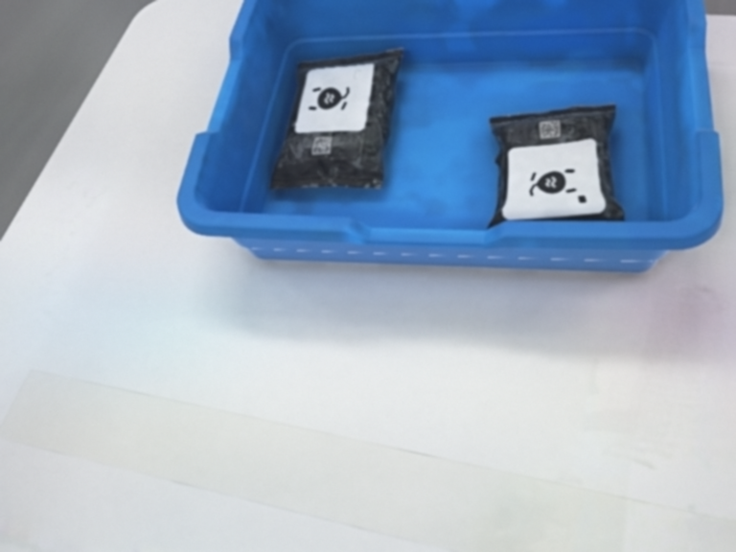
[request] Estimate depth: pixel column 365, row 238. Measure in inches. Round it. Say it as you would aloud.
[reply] Seventeen inches
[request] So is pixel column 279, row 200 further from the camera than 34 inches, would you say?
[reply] No
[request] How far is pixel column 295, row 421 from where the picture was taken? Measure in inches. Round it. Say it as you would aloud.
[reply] Eighteen inches
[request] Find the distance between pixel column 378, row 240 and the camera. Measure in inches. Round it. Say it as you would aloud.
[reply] Seventeen inches
